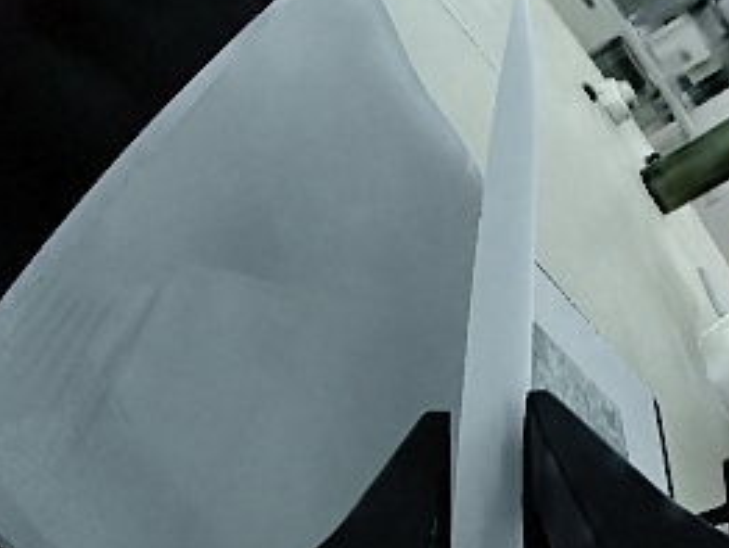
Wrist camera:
(1) Not the pixel distance, the real one: how far is point x=212, y=410 from point x=12, y=143, in mm?
Solution: 90
(2) How far away does point x=285, y=23 sit from the point where this was shot, in mm?
Solution: 245
(3) what is distance of point x=268, y=471 to the camera
Give it in mm.
Solution: 173
(4) How far off is the thermos bottle located at x=669, y=182 from whoever took this picture, in mm?
Solution: 886
(5) Quick one: depth of point x=671, y=421, in mm?
Solution: 487
(6) Please tell me the depth of point x=12, y=143 as seen from the camera. Give it in mm.
Solution: 168
